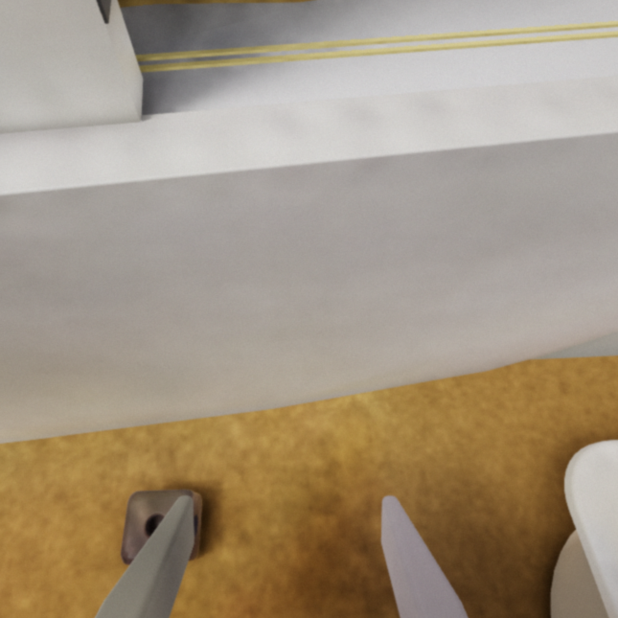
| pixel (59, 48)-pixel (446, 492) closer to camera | pixel (59, 48) |
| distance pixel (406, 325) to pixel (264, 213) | 0.11 m |
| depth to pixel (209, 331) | 0.17 m |
